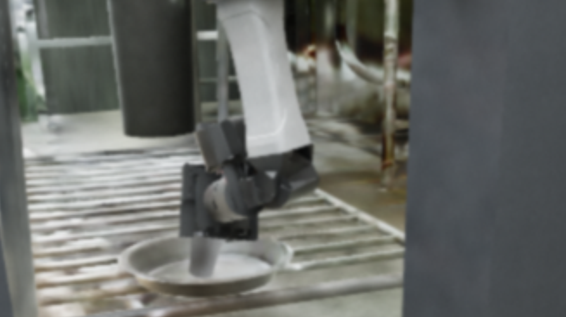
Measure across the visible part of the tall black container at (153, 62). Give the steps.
Physical size ≈ 30.1 cm
Edges: (116, 64), (193, 61)
Size in the image = √((193 - 116)² + (64 - 61)²) = 77 px
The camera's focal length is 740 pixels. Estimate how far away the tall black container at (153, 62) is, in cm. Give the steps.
Depth = focal length × physical size / size in the image = 740 × 30.1 / 77 = 289.3 cm
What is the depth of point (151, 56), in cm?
281.7
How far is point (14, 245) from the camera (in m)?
0.919
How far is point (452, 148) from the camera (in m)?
0.694
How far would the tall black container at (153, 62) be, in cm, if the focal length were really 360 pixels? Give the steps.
Depth = focal length × physical size / size in the image = 360 × 30.1 / 77 = 140.7 cm
